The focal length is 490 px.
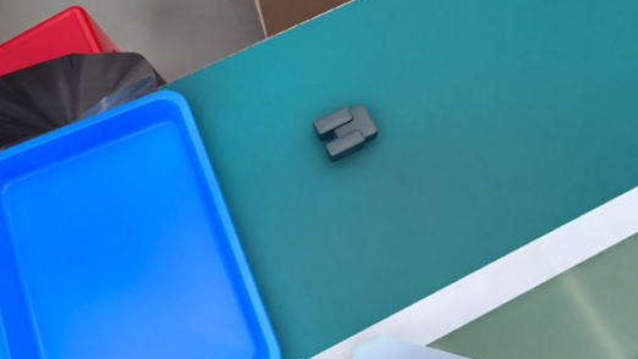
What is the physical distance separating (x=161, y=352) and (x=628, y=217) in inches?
19.91

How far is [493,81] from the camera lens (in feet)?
1.868

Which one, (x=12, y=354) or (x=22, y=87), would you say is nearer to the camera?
(x=12, y=354)

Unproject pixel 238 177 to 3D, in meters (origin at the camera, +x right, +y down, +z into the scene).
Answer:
(-0.089, -0.002, 0.548)

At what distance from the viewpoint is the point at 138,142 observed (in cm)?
56.2

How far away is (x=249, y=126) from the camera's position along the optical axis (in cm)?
56.5

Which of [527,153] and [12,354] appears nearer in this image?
[12,354]

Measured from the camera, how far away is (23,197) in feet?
1.799

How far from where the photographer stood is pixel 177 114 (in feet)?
1.806

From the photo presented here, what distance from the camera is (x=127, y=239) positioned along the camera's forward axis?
529mm

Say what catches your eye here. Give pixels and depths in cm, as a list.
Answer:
- blue tray (70, 247): 53.0 cm
- dark grey clip (356, 130): 53.2 cm

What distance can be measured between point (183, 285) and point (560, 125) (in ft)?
1.472

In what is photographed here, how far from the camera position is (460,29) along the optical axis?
1.935ft

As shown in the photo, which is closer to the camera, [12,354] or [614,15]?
[12,354]

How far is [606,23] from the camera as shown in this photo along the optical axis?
0.585m

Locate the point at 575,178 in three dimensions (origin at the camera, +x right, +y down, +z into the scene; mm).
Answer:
(279, -1, 534)

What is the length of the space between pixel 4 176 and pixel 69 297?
15.8 cm

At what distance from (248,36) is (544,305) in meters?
1.166
